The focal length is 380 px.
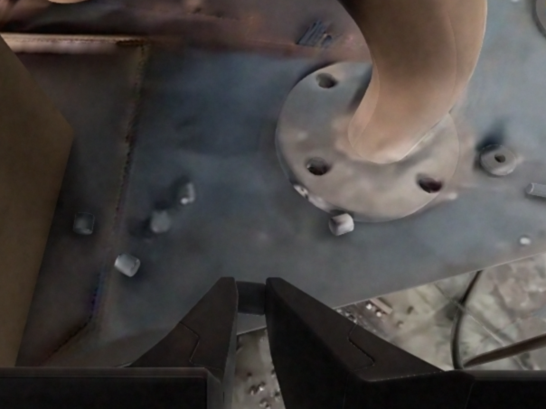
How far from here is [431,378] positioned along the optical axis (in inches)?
1.62

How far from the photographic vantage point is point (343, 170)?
210mm

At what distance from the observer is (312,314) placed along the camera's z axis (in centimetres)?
8.0

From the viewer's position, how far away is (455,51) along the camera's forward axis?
0.13m

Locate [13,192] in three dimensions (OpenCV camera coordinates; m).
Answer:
(-0.115, -0.005, 0.151)

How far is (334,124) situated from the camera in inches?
8.70

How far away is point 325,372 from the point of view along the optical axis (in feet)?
0.21

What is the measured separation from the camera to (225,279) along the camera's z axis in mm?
101

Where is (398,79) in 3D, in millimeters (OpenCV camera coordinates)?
(42, -43, 143)

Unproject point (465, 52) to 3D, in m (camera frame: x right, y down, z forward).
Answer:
(0.058, -0.047, 0.133)

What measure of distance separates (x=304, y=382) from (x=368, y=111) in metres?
0.14

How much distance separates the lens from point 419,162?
0.22 m

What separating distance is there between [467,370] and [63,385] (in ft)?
0.12

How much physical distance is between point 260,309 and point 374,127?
0.11 meters

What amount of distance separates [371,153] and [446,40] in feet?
0.28

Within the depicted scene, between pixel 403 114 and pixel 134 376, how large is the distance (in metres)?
0.15

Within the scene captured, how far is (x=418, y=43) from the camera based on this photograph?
12.4cm
